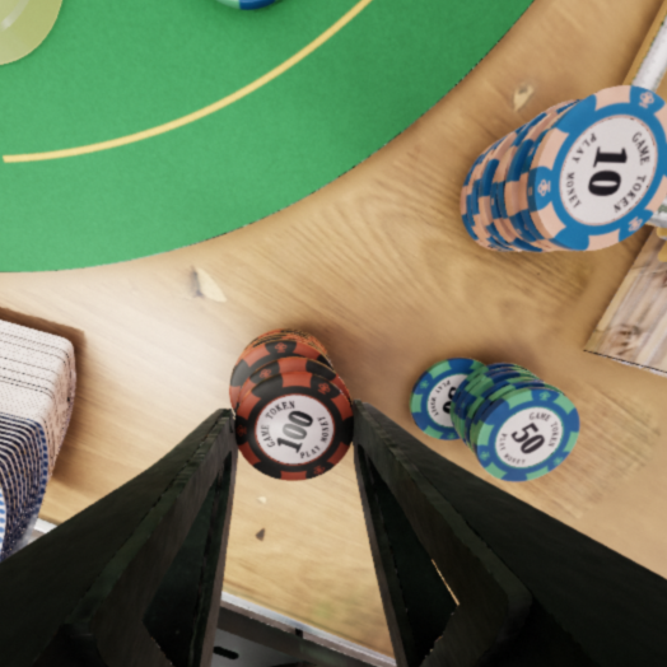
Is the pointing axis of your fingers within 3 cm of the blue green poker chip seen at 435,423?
No
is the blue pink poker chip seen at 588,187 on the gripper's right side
Yes
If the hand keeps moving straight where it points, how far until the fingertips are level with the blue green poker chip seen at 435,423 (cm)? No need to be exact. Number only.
2
